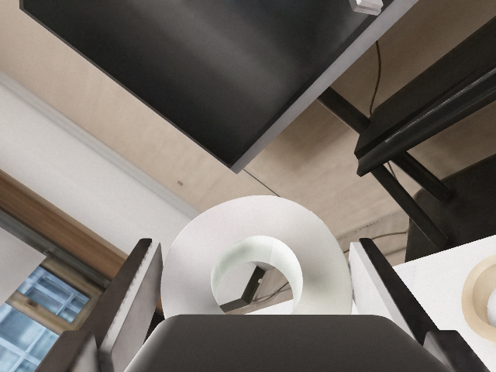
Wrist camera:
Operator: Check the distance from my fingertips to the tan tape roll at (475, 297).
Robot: 349 millimeters
